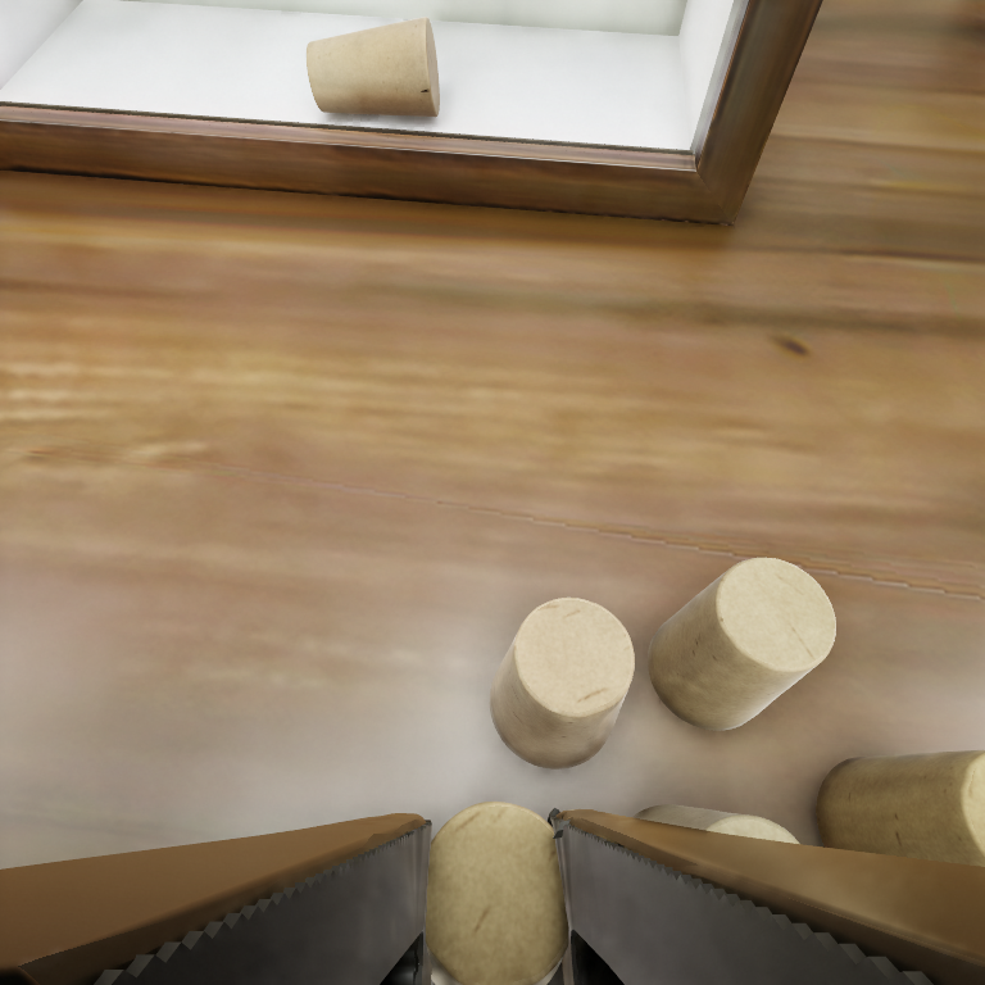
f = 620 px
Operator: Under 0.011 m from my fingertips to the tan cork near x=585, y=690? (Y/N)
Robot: N.
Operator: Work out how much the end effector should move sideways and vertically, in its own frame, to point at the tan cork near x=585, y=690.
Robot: Right by 0.011 m and up by 0.017 m.
